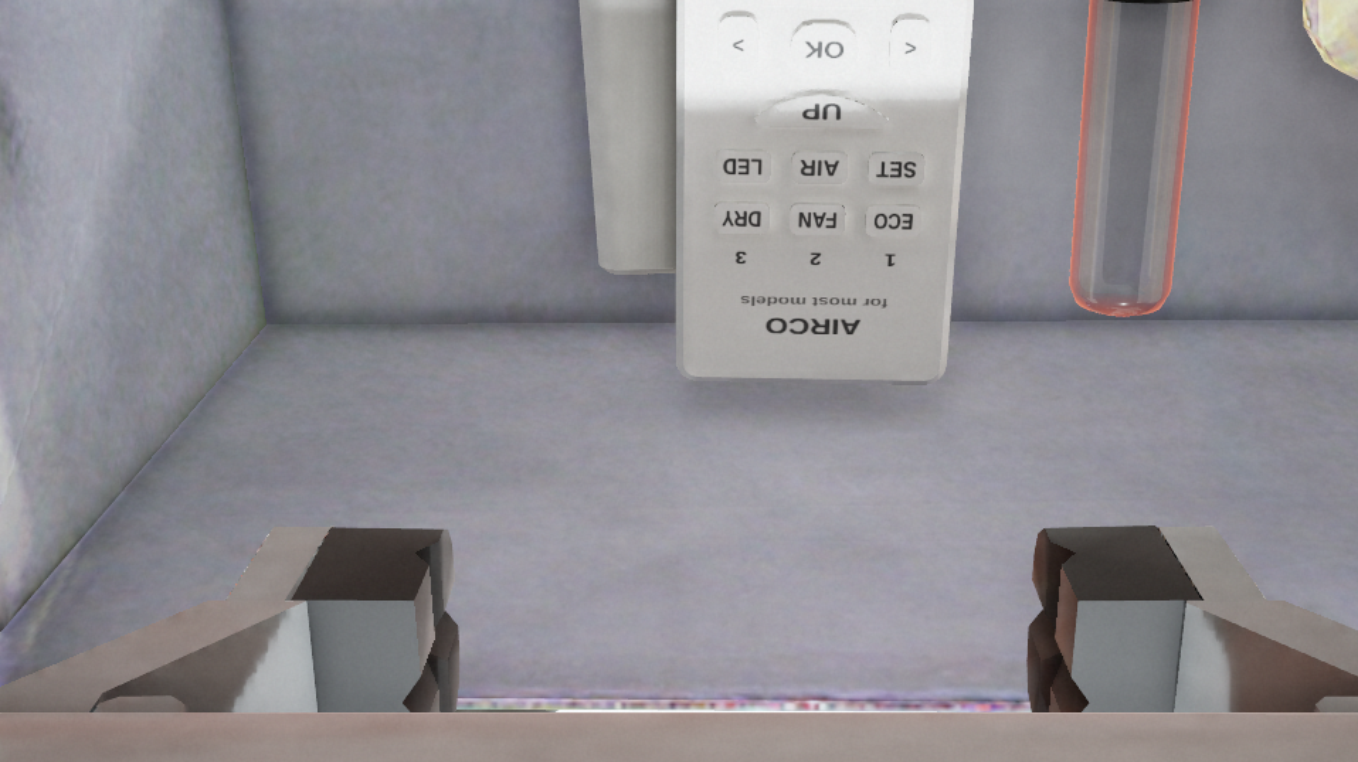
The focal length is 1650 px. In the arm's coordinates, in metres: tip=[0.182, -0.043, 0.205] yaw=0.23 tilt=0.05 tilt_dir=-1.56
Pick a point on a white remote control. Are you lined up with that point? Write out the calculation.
White remote control: at (863, 149)
Where the gripper would land: (744, 228)
Error right in the image ≈ 0.018 m
Error up in the image ≈ 0.012 m
Image right, in the arm's axes = (cos(yaw), sin(yaw)) = (cos(0.23), sin(0.23)) = (0.974, 0.228)
Image up, in the arm's axes = (-sin(yaw), cos(yaw)) = (-0.228, 0.974)
Move = error right × image right + error up × image up = 0.018 × (0.974, 0.228) + 0.012 × (-0.228, 0.974) = (0.015, 0.016) m
Goal = tip + move = (0.182, -0.043) + (0.015, 0.016) = (0.197, -0.027) m
Length of the move = √(0.015² + 0.016²) = 0.022 m
Lined up (within 0.02 m)? 0.022 ≥ 0.02, so no
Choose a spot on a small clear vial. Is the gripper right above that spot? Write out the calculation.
Small clear vial: at (1120, 74)
Where the gripper would land: (744, 228)
Error right in the image ≈ 0.061 m
Error up in the image ≈ 0.018 m
Image right, in the arm's axes = (cos(yaw), sin(yaw)) = (cos(0.23), sin(0.23)) = (0.974, 0.228)
Image up, in the arm's axes = (-sin(yaw), cos(yaw)) = (-0.228, 0.974)
Move = error right × image right + error up × image up = 0.061 × (0.974, 0.228) + 0.018 × (-0.228, 0.974) = (0.055, 0.031) m
Goal = tip + move = (0.182, -0.043) + (0.055, 0.031) = (0.237, -0.012) m
Length of the move = √(0.055² + 0.031²) = 0.063 m
Lined up (within 0.02 m)? 0.063 ≥ 0.02, so no
